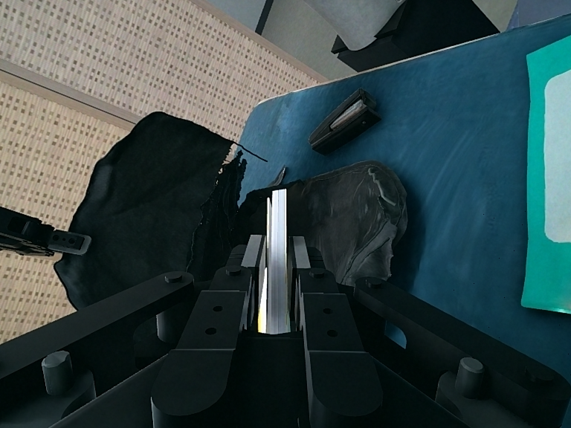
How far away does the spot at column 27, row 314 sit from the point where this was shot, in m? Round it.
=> 1.08 meters
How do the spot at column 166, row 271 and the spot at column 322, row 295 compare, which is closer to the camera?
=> the spot at column 322, row 295
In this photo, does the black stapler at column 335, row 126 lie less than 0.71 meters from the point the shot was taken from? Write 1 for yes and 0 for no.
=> 1
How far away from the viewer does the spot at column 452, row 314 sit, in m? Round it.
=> 0.29 meters
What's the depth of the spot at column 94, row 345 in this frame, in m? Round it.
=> 0.08 meters
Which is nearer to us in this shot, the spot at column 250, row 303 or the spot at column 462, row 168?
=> the spot at column 250, row 303
